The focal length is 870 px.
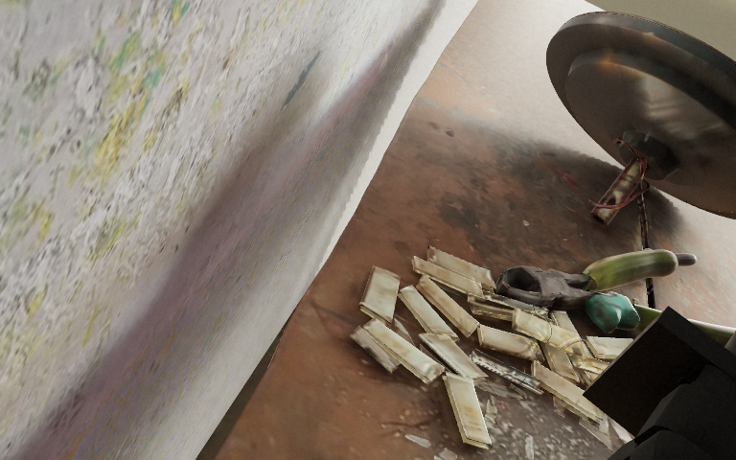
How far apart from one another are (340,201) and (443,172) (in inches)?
21.67

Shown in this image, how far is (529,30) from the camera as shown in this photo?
950 mm

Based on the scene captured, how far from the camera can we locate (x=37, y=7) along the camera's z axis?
0.648ft

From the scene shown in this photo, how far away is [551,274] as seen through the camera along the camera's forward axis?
50.0 cm

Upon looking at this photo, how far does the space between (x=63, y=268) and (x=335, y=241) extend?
107.5 cm

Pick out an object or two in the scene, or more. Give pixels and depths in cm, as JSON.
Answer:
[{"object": "slot insulator", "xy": [452, 307], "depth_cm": 44.8}, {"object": "green handled pliers", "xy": [612, 317], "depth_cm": 48.5}]

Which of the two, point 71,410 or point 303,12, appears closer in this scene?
point 71,410

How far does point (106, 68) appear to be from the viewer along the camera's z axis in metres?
0.249

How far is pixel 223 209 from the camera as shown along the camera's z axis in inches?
19.09

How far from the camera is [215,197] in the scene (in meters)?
0.452

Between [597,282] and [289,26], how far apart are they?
233mm

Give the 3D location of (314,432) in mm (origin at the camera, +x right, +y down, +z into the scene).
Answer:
(-21, 81, 346)

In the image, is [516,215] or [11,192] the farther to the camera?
[516,215]

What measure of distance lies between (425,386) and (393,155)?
0.704 ft

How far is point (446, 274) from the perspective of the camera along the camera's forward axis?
471 mm

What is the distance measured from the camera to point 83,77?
0.779 ft

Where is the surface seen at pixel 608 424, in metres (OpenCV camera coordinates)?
(0.117, 0.095, 0.425)

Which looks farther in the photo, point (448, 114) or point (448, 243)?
point (448, 114)
